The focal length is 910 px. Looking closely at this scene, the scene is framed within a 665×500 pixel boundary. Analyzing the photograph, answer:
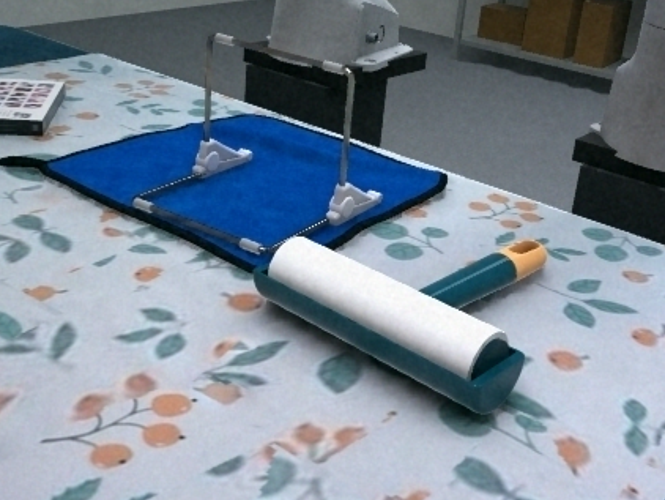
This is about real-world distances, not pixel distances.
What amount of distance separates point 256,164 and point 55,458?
43.9 cm

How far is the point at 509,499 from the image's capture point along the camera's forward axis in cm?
46.9

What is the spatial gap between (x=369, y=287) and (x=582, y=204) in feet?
1.62

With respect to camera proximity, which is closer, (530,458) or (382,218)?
(530,458)

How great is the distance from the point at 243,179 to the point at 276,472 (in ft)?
1.31

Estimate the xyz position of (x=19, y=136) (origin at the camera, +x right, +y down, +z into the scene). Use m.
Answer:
(-0.305, -0.111, 0.901)

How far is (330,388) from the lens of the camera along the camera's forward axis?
1.796ft

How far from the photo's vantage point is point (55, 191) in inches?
30.93

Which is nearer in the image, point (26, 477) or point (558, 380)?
point (26, 477)

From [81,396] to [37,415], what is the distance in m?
0.03

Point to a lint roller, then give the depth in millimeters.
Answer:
[451, 339], 524 millimeters

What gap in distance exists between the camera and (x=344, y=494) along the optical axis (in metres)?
0.47

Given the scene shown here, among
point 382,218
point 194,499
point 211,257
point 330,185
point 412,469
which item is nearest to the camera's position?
point 194,499

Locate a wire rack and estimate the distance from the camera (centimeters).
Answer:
(341, 201), 74.5 centimeters

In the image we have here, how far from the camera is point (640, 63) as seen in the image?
36.40 inches

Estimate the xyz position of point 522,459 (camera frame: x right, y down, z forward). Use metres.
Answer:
(0.104, 0.115, 0.499)

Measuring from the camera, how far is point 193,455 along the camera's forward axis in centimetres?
48.4

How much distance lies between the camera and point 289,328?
1.993 ft

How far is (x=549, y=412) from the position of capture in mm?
542
